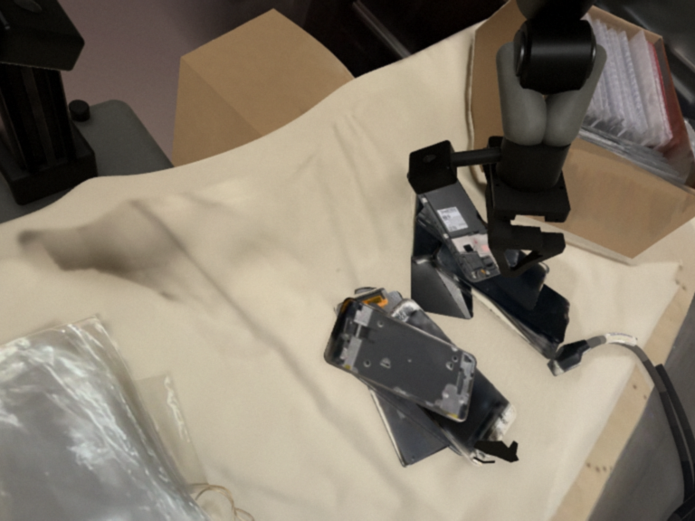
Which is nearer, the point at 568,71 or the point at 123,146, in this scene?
the point at 568,71

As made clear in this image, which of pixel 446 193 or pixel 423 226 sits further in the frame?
pixel 446 193

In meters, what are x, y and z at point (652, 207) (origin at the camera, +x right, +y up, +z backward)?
(0.362, 0.063, -0.612)

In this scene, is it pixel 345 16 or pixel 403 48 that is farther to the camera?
pixel 345 16

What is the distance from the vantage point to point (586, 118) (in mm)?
648

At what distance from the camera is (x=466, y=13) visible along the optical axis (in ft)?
3.217

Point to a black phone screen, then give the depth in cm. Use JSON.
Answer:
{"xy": [488, 404], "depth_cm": 49.6}

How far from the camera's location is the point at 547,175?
449 mm

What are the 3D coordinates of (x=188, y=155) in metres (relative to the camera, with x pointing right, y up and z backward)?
(-0.357, 0.237, -1.172)

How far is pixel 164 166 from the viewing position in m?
1.141

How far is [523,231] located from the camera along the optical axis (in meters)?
0.467

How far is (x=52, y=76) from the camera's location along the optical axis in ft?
2.635

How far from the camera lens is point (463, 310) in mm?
550

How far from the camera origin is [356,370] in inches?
18.22

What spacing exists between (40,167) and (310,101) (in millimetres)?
516

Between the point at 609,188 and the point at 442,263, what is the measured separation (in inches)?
8.77

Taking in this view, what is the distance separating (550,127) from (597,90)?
29.0 cm

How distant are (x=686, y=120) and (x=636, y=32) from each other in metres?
0.199
